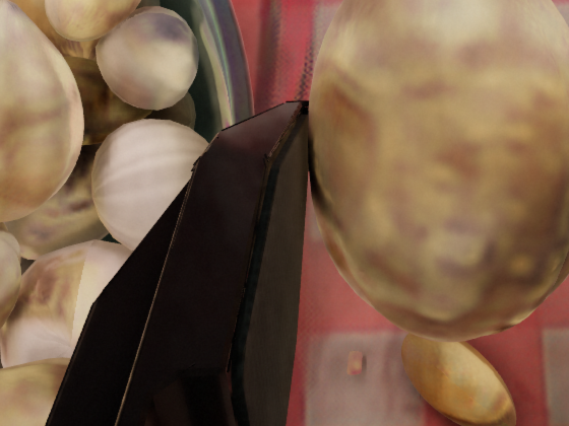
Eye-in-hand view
Question: What would you say the width of the mottled beige-brown teardrop at pixel (426,147) is?
Answer: About 41 mm.

